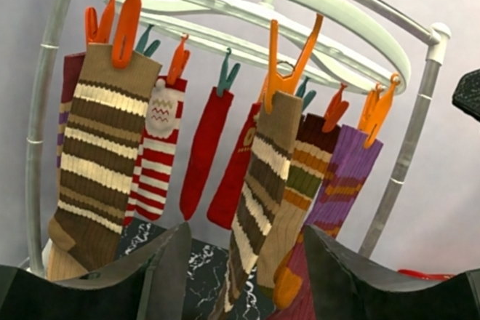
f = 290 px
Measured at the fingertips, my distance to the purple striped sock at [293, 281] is 0.19 m.
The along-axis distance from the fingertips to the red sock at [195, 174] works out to 0.27 m.
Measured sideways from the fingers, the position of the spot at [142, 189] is 0.18 m to the left.
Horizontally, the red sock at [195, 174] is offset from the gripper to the left.
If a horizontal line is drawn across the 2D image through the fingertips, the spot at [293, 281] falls below it.
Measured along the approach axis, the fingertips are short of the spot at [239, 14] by 0.16 m.
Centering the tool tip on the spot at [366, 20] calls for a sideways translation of 0.07 m to the right.
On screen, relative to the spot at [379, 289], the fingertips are higher.
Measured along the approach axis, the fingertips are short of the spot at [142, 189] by 0.23 m.
